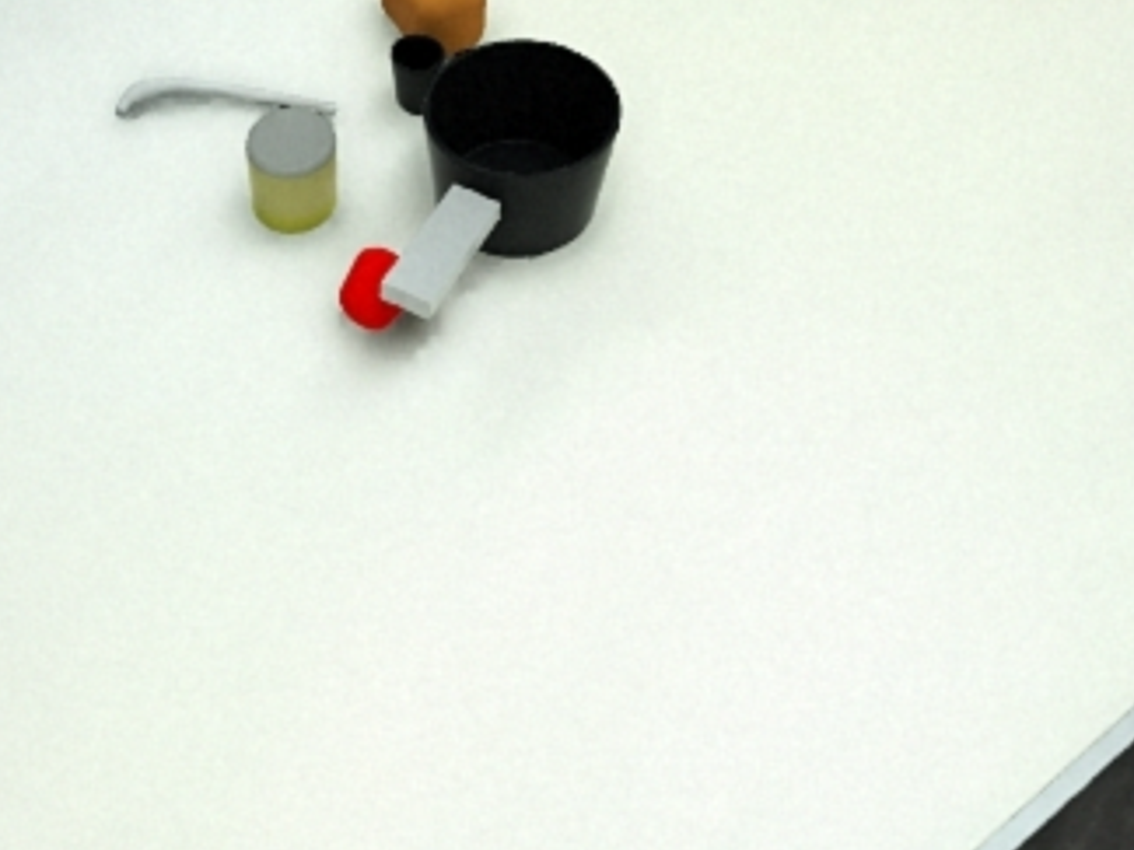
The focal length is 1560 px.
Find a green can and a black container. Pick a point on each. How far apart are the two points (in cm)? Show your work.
Green can: pixel (299, 166), depth ~ 76.9 cm
Black container: pixel (540, 103), depth ~ 82.9 cm
Gap across the image ~ 12.7 cm
Depth gap = 82.9 - 76.9 = 6.0 cm
Distance = sqrt(gap across the image**2 + depth gap**2) = sqrt(12.7**2 + 6.0**2) = 14.0 cm
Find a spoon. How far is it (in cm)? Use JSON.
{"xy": [155, 89], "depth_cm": 84.5}
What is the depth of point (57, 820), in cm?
63.9
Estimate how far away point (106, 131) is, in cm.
84.0
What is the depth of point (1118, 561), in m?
0.738
